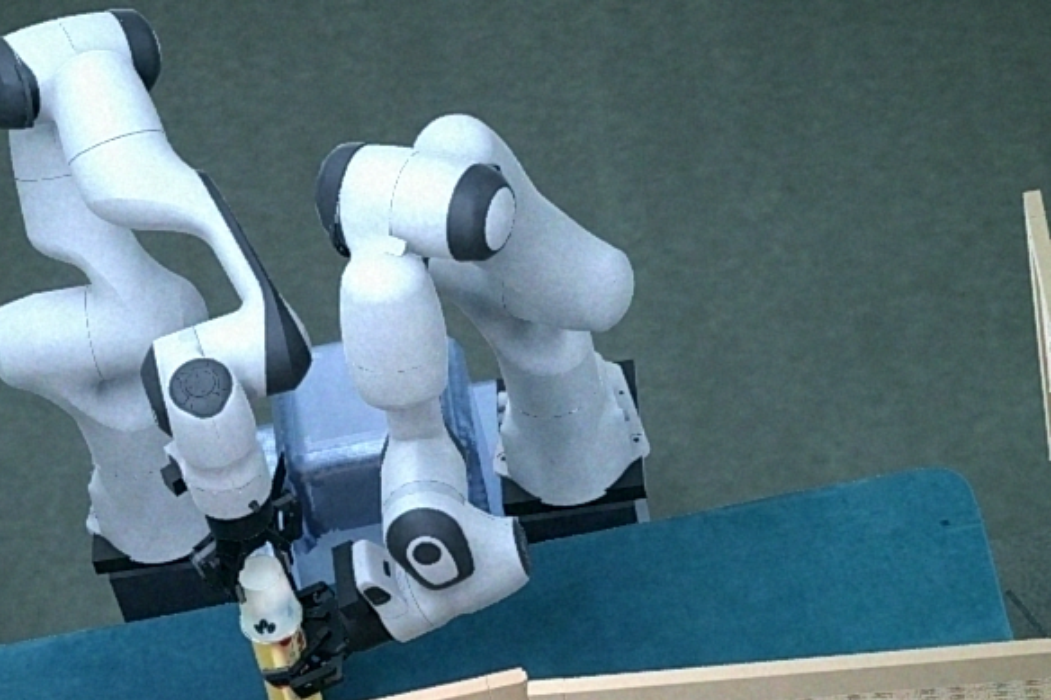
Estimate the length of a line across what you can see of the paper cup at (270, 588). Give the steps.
Real size ~ 10.4 cm
Edge pixels: (270, 554), (270, 643)
Apparent size = 643 - 554 = 89 px
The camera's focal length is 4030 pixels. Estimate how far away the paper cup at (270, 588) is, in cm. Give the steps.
Depth = focal length * real size / apparent size = 4030 * 10.4 / 89 = 470.9 cm
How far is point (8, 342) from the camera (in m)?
4.590
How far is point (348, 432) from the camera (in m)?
4.888
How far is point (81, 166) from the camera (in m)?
4.337
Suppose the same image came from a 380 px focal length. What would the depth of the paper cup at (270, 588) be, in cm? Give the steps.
Depth = focal length * real size / apparent size = 380 * 10.4 / 89 = 44.4 cm
